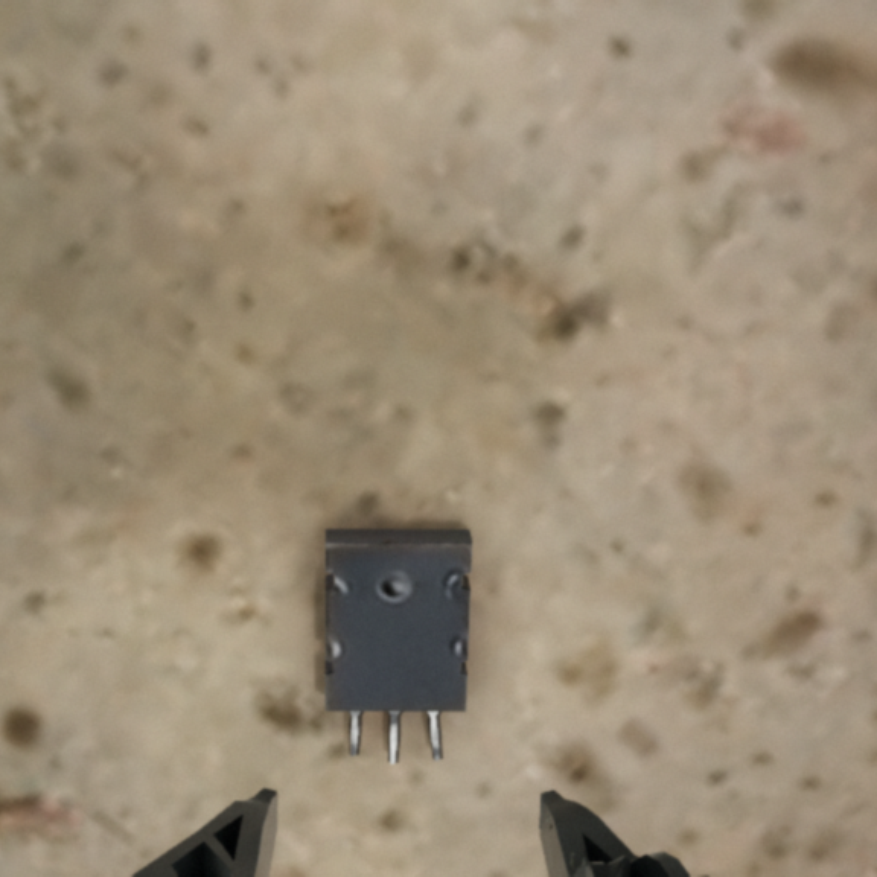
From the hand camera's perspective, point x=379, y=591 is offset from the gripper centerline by 0.006 m up.
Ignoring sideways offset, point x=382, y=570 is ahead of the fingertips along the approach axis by 0.043 m.
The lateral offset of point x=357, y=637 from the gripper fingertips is 0.005 m left.
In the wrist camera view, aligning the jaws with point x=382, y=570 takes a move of 0.001 m left and 0.009 m up.
